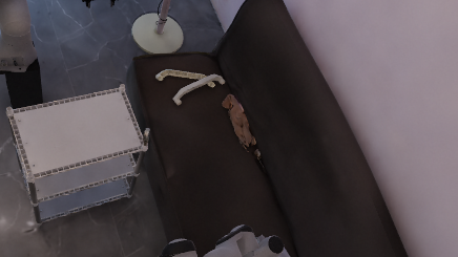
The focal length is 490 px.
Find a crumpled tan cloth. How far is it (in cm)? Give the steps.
Location: (227, 103)
Edges: (228, 96), (249, 143)
Span in pixels = √((249 - 228)² + (143 - 96)²) = 51 px
Real span ≈ 28.4 cm
Distance from the camera = focal length · real span / span in pixels = 490 · 28.4 / 51 = 272.9 cm
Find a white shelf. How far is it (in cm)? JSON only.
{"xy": [78, 145], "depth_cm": 191.2}
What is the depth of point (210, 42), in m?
3.118
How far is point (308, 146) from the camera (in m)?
2.227
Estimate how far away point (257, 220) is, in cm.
238.9
